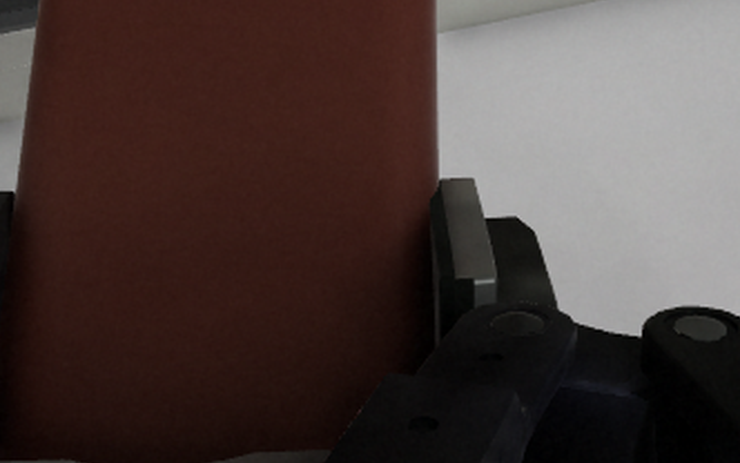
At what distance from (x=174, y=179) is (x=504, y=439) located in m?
0.070

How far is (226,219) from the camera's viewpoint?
0.560 feet

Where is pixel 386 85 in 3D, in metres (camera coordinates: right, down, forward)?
(0.002, -0.019, 0.177)

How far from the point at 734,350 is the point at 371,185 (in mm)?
56

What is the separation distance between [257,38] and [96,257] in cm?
3.5

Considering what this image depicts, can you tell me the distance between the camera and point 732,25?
0.388 m

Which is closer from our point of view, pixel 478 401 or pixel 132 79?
pixel 478 401

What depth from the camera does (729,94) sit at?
14.99 inches

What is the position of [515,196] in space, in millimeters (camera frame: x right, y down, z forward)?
(40, -9, 373)

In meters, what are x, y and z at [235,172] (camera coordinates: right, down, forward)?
(-0.017, -0.007, 0.173)

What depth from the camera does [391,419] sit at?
0.384 feet

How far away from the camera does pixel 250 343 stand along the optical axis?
0.164m

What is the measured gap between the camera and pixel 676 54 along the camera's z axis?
385 mm

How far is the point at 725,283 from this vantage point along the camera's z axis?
0.363 meters

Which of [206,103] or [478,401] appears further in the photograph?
[206,103]

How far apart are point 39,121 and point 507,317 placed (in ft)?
0.233

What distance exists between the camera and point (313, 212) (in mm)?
170

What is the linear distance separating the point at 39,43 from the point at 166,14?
0.018m

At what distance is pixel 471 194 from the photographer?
0.574ft

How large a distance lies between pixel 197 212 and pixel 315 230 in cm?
1.5
